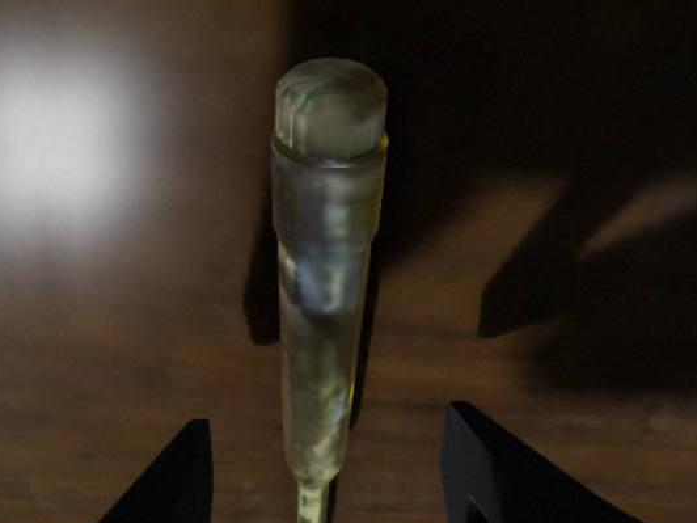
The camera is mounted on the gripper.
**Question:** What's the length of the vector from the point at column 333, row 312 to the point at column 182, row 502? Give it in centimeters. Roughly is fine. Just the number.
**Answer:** 3

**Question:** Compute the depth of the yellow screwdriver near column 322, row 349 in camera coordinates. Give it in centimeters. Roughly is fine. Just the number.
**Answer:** 9

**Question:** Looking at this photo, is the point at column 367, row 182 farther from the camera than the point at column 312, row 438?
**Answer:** no

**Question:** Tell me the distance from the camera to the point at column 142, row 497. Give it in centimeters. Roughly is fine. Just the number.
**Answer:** 7

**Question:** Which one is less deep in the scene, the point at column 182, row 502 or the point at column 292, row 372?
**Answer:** point at column 182, row 502

